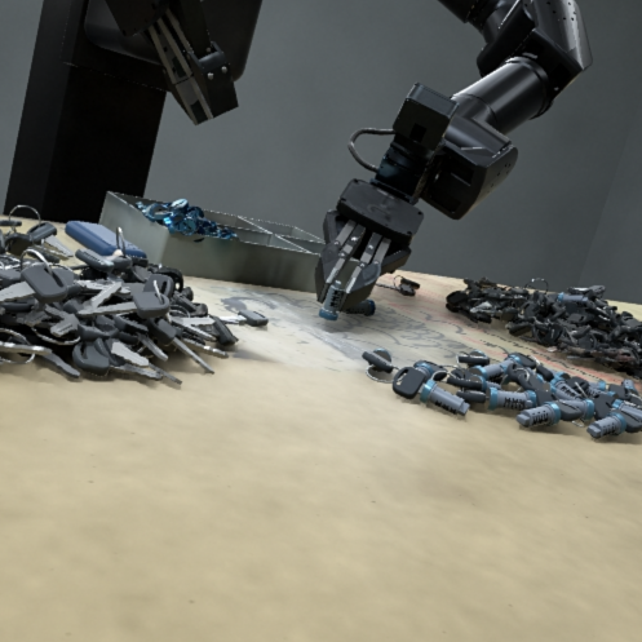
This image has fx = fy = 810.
Tell me the distance from the camera to the spot at [299, 517]. Tell me briefly.
I'd estimate 35.7 cm.
Please tell me the depth of the spot at [58, 78] as seen from the camera. Tell me briefly.
Depth: 114.0 cm.
From where this photo was taken, how far away is the spot at [344, 278]? Tell me briefly.
Looks like 87.2 cm.
Next, the distance between the spot at [109, 151] and the spot at [58, 78]. Tell me briefly.
Roughly 12.1 cm in a straight line.
Distance of the spot at [109, 151] from the lens? Tell me briefly.
Approximately 117.3 cm.
